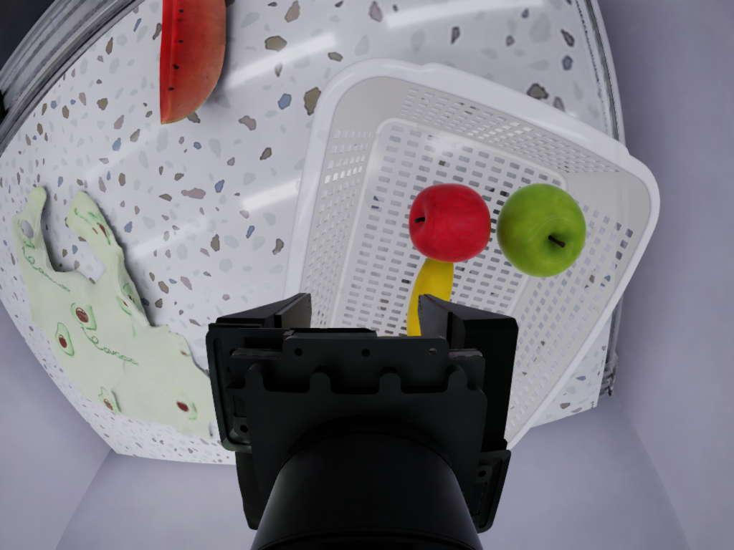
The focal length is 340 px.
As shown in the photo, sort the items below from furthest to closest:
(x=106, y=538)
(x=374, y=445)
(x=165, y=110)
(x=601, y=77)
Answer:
1. (x=106, y=538)
2. (x=601, y=77)
3. (x=165, y=110)
4. (x=374, y=445)

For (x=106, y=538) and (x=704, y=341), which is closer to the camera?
(x=704, y=341)

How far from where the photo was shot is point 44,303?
0.393 meters

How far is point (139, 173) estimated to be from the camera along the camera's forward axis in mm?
309

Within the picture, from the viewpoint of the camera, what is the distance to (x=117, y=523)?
1.470 ft

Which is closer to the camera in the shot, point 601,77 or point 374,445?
point 374,445

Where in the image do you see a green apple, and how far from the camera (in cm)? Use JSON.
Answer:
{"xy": [531, 222], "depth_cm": 23.5}

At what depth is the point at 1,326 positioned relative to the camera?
44.4cm

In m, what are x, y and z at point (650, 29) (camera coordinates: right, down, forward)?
(0.267, -0.232, 0.177)

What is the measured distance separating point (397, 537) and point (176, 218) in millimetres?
375

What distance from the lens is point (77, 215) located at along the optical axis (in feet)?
1.035

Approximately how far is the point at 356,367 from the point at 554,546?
17.85 inches

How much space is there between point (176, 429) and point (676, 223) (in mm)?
800

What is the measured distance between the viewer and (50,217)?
33.8 cm

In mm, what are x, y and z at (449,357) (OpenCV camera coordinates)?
(25, 25, 98)

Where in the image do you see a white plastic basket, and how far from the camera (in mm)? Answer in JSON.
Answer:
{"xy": [358, 110], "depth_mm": 212}

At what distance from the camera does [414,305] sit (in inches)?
12.62

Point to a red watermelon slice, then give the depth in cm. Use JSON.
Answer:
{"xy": [201, 34], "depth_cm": 21.2}

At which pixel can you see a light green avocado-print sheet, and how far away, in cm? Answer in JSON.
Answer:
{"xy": [110, 363], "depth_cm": 43.1}

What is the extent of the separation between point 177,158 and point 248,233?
0.114 m

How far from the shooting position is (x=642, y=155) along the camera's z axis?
0.276 m

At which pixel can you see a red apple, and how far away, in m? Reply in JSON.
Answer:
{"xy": [459, 232], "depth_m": 0.244}
